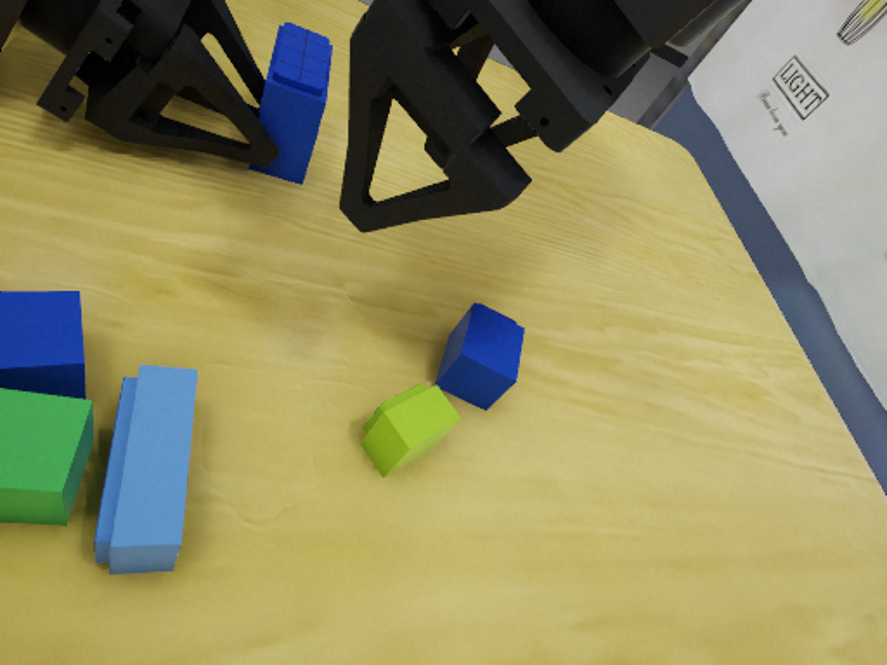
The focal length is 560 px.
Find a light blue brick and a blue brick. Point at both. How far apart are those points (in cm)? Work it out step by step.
Light blue brick: pixel (151, 411), depth ≈ 19.4 cm
Blue brick: pixel (487, 335), depth ≈ 28.9 cm
Difference in the image plane ≈ 12.6 cm
Depth difference = 28.9 − 19.4 = 9.5 cm
Distance = √(difference in the image plane² + depth difference²) = √(12.6² + 9.5²) = 15.8 cm
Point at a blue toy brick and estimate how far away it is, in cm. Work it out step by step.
Pixel: (295, 87)
Opposite edges: (268, 68), (328, 83)
Size in the image = √((328 − 268)² + (83 − 68)²) = 62 px
Physical size ≈ 3.2 cm
Depth = focal length × physical size ÷ size in the image = 560 × 3.2 ÷ 62 = 28.9 cm
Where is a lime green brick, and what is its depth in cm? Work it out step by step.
Pixel: (407, 414)
Opposite edges: (365, 452), (447, 400)
Size in the image = √((447 − 365)² + (452 − 400)²) = 97 px
Physical size ≈ 4.4 cm
Depth = focal length × physical size ÷ size in the image = 560 × 4.4 ÷ 97 = 25.4 cm
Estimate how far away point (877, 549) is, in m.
0.383
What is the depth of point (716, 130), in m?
0.747
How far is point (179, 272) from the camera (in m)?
0.268
